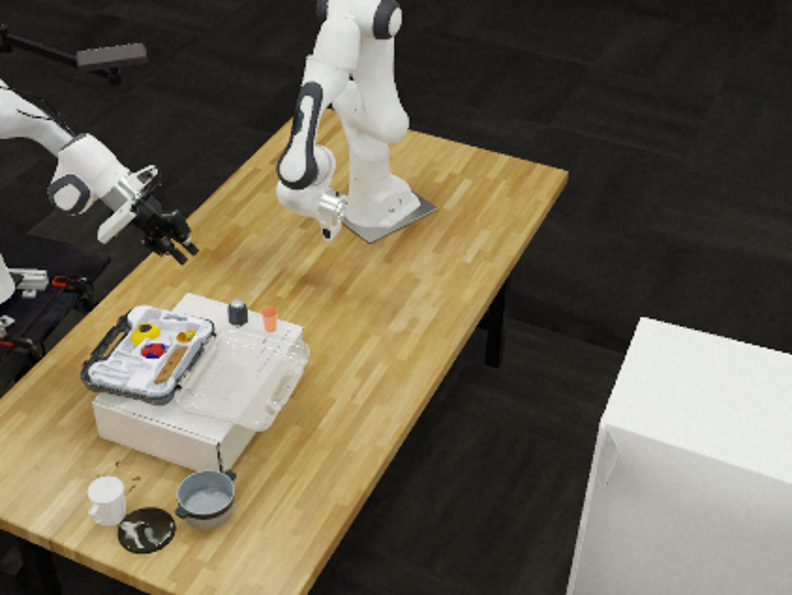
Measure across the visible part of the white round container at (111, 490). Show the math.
Actual size ≈ 10.3 cm
Edges: (106, 477), (106, 525)
Size in the image = 525 − 477 = 48 px
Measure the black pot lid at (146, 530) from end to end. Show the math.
Actual size ≈ 12.1 cm
Edges: (118, 530), (175, 530)
Size in the image = 175 − 118 = 57 px
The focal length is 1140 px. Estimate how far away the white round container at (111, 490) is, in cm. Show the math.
Distance = focal length × actual size ÷ size in the image = 1140 × 10.3 ÷ 48 = 244.6 cm
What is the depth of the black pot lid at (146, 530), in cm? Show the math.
Distance = focal length × actual size ÷ size in the image = 1140 × 12.1 ÷ 57 = 242.0 cm
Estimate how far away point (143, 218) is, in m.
2.471
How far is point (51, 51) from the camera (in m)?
3.057
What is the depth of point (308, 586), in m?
2.366
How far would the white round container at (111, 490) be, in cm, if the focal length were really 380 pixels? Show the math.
Distance = focal length × actual size ÷ size in the image = 380 × 10.3 ÷ 48 = 81.5 cm
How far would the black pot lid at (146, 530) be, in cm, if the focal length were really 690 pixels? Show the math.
Distance = focal length × actual size ÷ size in the image = 690 × 12.1 ÷ 57 = 146.5 cm
